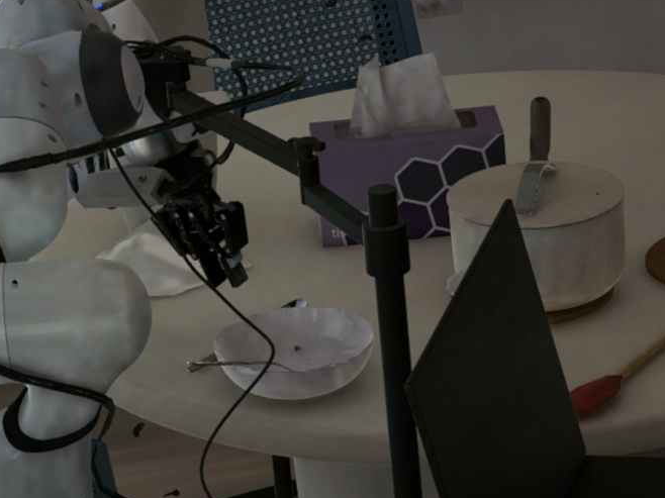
(1) 8 ft — is the spatula at (591, 400) closer than that to the camera?
Solution: No.
(2) Is it the case that the white cookware at (569, 188) lies farther from the camera than the point at (512, 209)?
Solution: Yes.
(3) Tell me the distance from the camera to the point at (415, 280). In feet, please. A rough figure will do.
Solution: 14 ft.
(4) What's the distance to the point at (24, 51) from the camera position? In feet, please. A rough figure will do.
Solution: 12 ft.
